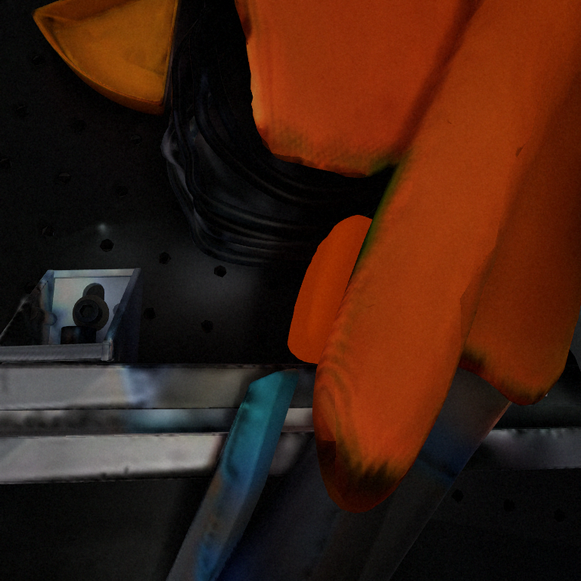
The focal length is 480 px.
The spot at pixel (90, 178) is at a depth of 21.6 cm.
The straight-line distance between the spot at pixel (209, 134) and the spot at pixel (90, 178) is 6.8 cm.
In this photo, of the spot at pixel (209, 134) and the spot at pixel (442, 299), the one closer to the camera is the spot at pixel (442, 299).
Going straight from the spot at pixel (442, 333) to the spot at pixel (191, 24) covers 20.9 cm.
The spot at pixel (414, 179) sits 9.4 cm from the camera.
